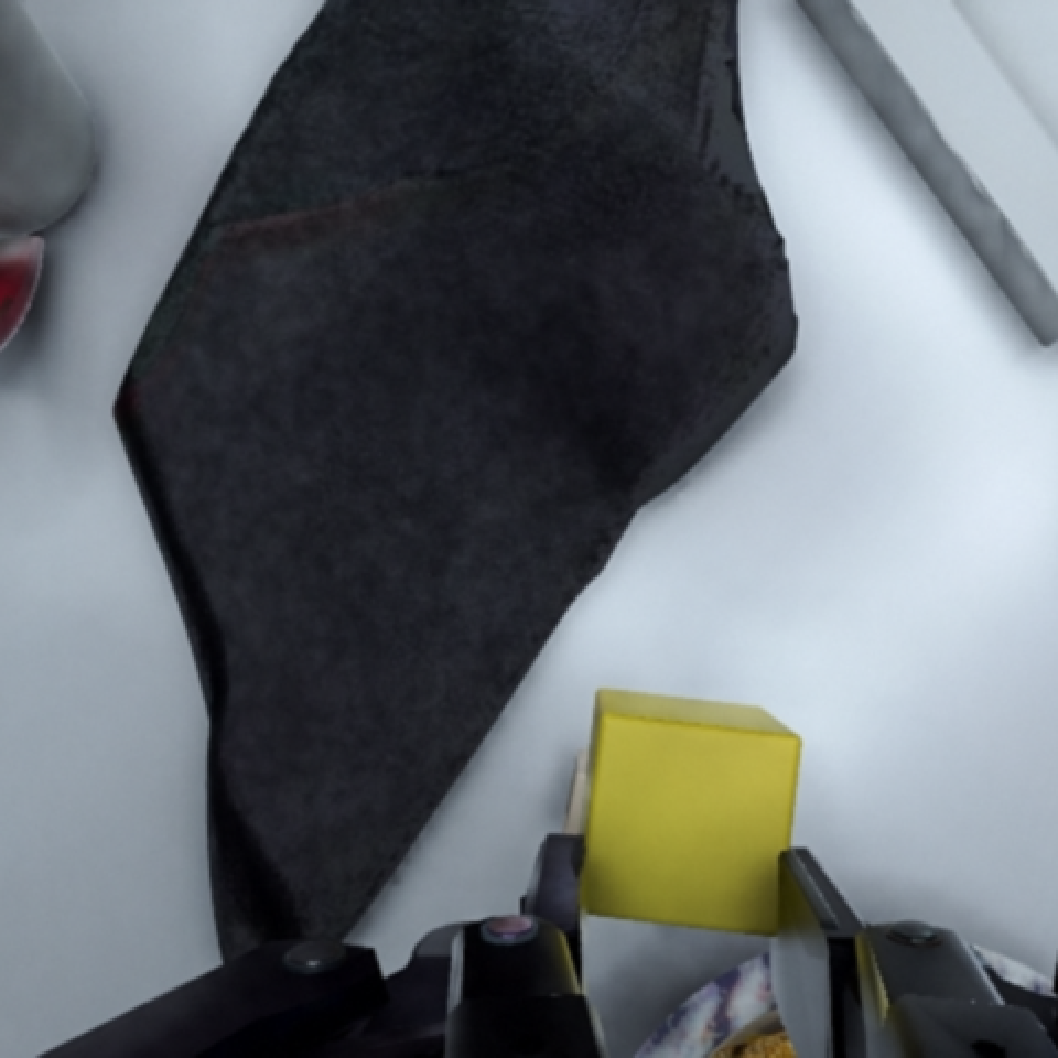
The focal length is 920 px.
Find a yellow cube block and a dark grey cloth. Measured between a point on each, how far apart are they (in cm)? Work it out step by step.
Yellow cube block: pixel (679, 807), depth ≈ 13.2 cm
Dark grey cloth: pixel (435, 270), depth ≈ 25.4 cm
Offset across the image ≈ 12.6 cm
Depth offset = 25.4 - 13.2 = 12.2 cm
Straight-line distance = √(offset across the image² + depth offset²) = √(12.6² + 12.2²) = 17.5 cm
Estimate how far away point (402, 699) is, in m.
0.254
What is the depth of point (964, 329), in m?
0.268
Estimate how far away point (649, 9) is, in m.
0.257
